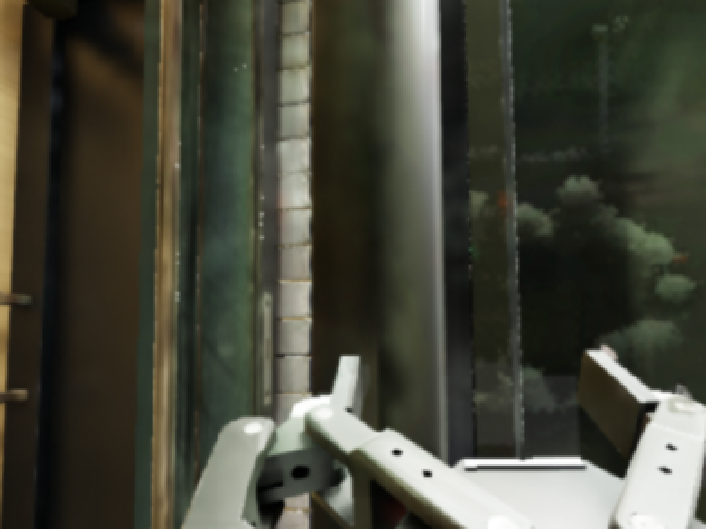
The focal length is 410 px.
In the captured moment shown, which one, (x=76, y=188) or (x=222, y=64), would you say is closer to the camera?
(x=222, y=64)

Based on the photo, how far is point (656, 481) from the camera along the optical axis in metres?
0.071

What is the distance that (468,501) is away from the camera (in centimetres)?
6.9

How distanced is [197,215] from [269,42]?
12.2cm

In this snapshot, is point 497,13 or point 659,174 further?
point 497,13

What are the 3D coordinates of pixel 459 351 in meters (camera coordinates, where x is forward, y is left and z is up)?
(0.513, -0.143, -0.119)

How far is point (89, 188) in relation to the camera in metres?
0.852

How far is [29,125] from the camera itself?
0.891 meters

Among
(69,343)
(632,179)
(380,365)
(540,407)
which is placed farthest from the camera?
(69,343)

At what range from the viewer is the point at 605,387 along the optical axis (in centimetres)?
12.9

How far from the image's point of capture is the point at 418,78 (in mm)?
255

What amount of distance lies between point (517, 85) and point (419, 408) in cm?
50.2

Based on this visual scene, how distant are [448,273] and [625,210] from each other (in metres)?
0.224

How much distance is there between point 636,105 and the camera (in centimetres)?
51.4

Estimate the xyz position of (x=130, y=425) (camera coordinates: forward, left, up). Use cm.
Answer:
(72.4, 38.7, -29.5)

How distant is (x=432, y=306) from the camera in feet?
0.765

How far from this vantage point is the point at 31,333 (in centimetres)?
79.5

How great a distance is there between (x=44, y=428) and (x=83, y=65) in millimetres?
694

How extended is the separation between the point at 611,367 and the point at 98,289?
2.848 ft

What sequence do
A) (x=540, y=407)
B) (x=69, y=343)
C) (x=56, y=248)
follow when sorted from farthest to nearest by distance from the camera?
(x=56, y=248)
(x=69, y=343)
(x=540, y=407)

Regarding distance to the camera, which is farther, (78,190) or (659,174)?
(78,190)

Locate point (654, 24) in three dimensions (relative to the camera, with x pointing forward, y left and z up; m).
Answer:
(0.530, -0.377, 0.287)

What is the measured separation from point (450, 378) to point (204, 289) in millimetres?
359
